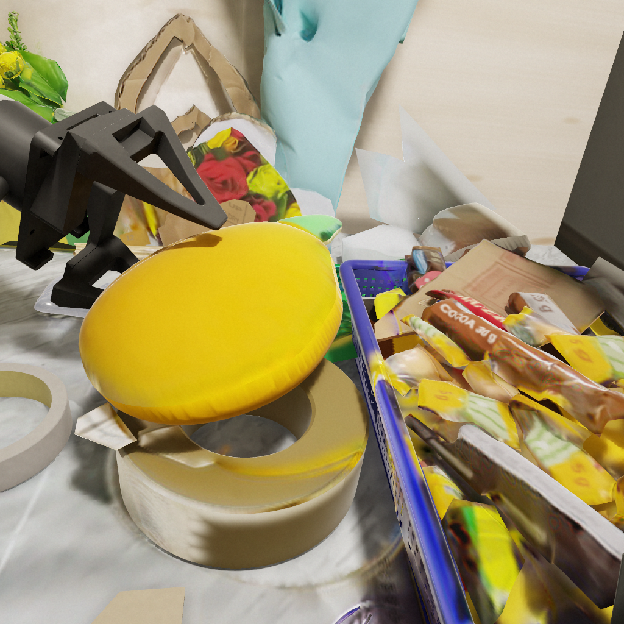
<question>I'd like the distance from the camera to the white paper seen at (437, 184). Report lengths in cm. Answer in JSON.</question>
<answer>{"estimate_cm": 58.6}</answer>
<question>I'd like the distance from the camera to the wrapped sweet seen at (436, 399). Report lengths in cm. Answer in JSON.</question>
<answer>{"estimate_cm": 25.6}</answer>
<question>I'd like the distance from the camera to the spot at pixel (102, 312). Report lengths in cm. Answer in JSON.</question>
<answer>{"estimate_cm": 25.9}</answer>
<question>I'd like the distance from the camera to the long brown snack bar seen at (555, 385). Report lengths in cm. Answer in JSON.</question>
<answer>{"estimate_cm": 24.6}</answer>
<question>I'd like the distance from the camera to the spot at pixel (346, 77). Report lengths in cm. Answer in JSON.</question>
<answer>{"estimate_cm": 48.9}</answer>
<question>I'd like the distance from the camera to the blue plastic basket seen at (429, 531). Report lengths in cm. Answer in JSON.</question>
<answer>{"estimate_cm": 19.9}</answer>
